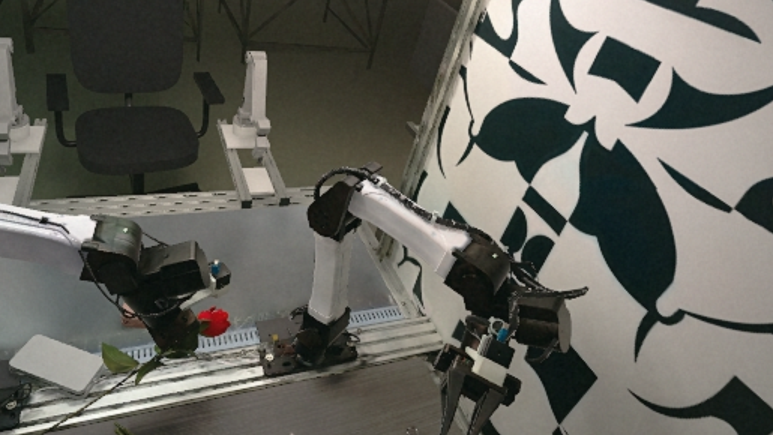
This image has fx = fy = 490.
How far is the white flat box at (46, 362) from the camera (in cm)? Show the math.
Real size ≈ 15.0 cm
Edges: (18, 352), (95, 380)
Apparent size = √((95 − 18)² + (380 − 352)²) = 82 px
Depth = focal length × real size / apparent size = 490 × 15.0 / 82 = 89.6 cm
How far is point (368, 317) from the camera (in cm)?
112.1
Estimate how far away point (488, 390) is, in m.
0.603
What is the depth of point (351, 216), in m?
0.805
